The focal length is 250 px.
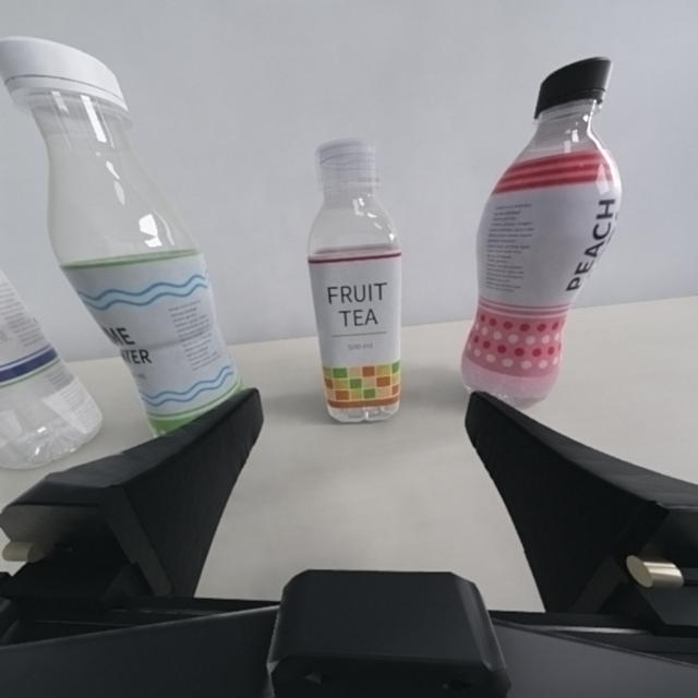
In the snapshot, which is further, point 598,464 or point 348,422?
point 348,422

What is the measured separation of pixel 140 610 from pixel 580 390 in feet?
1.005

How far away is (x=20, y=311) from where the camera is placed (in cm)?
17.3

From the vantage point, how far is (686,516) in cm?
4.6

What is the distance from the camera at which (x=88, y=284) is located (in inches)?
4.99

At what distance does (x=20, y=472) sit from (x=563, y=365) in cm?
48.6

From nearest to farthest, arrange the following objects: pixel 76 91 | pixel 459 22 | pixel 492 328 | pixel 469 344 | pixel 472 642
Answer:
1. pixel 472 642
2. pixel 76 91
3. pixel 492 328
4. pixel 469 344
5. pixel 459 22

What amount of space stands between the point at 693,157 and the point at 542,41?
26.4 cm

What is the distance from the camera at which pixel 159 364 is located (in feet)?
0.504

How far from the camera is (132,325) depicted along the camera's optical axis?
13.9cm

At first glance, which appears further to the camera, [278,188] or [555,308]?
[278,188]

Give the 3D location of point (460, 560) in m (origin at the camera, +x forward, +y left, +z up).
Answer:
(0.122, -0.054, -0.103)

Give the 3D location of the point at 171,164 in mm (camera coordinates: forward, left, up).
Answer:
(281, 199, 207)

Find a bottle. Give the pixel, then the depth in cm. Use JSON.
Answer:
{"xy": [157, 275], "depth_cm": 13.5}

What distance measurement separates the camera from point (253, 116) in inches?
10.64

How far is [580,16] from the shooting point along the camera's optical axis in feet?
0.854

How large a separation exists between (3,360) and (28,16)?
12.64 inches

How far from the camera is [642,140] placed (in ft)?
1.032
